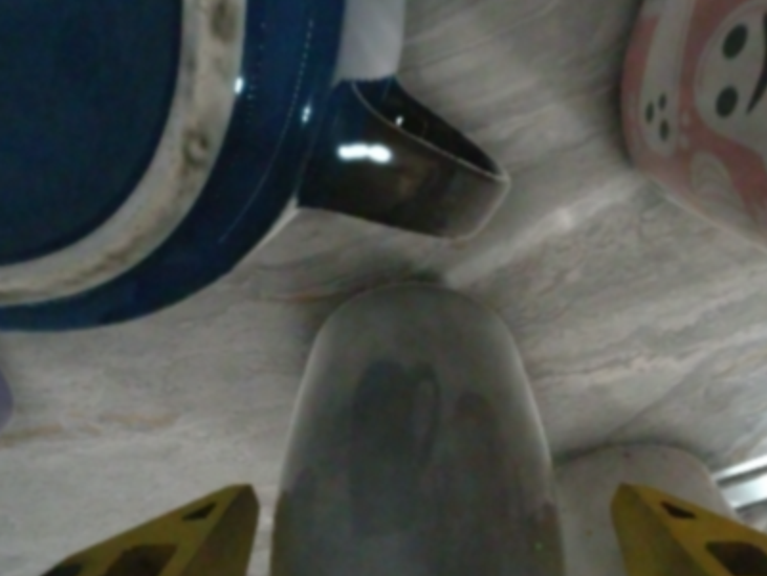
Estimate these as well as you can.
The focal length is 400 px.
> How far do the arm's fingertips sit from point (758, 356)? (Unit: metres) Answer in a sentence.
Distance from the claw tips to point (758, 356) is estimated at 0.141 metres.
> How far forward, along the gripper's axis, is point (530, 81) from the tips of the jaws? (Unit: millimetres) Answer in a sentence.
Along the gripper's pointing direction, point (530, 81) lies ahead of the fingertips by 59 millimetres.
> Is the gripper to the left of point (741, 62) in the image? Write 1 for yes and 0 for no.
1
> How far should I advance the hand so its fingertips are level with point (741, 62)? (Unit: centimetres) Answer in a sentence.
Counting only the direction the gripper points, point (741, 62) is ahead of the jaw tips by 1.5 centimetres.
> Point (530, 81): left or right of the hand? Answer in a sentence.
Aligning the TCP with point (530, 81) requires a shift to the right.
